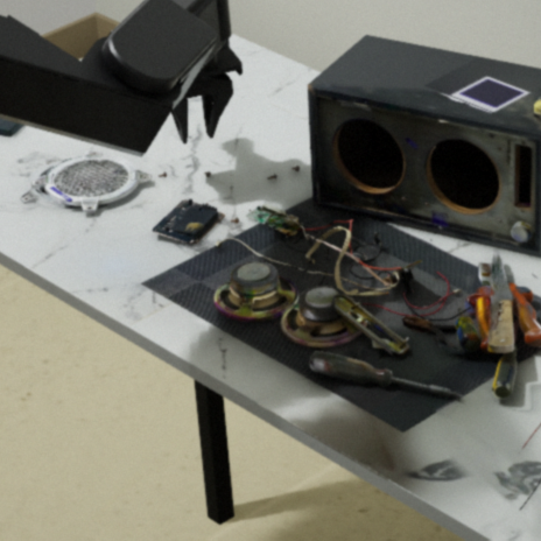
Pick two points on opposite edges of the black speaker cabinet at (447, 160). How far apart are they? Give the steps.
Physical size: about 20.6 cm
Edges: (434, 233), (468, 54)
Apparent size = sqrt((468 - 434)^2 + (233 - 54)^2) = 182 px
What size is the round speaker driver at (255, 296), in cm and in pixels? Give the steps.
Physical size: about 6.9 cm
Edges: (230, 275), (278, 316)
Apparent size = sqrt((278 - 230)^2 + (316 - 275)^2) = 63 px
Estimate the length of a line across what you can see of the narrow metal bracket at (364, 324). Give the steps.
Physical size: about 9.4 cm
Edges: (332, 301), (405, 353)
Apparent size = sqrt((405 - 332)^2 + (353 - 301)^2) = 90 px
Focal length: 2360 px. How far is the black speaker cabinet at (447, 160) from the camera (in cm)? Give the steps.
Distance = focal length * physical size / apparent size = 2360 * 20.6 / 182 = 267.1 cm
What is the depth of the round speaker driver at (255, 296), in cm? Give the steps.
Distance = focal length * physical size / apparent size = 2360 * 6.9 / 63 = 258.5 cm
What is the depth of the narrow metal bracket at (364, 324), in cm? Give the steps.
Distance = focal length * physical size / apparent size = 2360 * 9.4 / 90 = 246.5 cm
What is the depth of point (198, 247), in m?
2.638
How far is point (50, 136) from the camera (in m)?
2.889
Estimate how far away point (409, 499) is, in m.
2.231
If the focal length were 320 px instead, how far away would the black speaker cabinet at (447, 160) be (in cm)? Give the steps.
Distance = focal length * physical size / apparent size = 320 * 20.6 / 182 = 36.2 cm
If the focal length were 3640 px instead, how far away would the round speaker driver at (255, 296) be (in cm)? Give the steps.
Distance = focal length * physical size / apparent size = 3640 * 6.9 / 63 = 398.7 cm
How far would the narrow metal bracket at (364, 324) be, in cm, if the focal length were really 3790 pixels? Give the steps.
Distance = focal length * physical size / apparent size = 3790 * 9.4 / 90 = 395.8 cm
